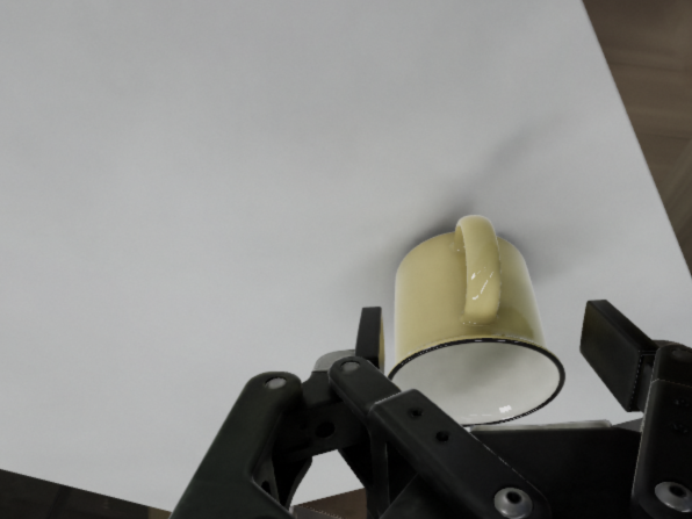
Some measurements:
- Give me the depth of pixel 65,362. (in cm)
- Depth: 41.9 cm.
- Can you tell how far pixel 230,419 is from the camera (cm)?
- About 10.0 cm from the camera.
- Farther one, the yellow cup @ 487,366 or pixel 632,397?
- The yellow cup @ 487,366 lies farther out.
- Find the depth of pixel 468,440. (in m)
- The depth is 0.079 m.
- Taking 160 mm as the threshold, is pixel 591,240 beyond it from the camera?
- Yes.
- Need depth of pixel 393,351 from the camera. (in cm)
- 36.6 cm or so.
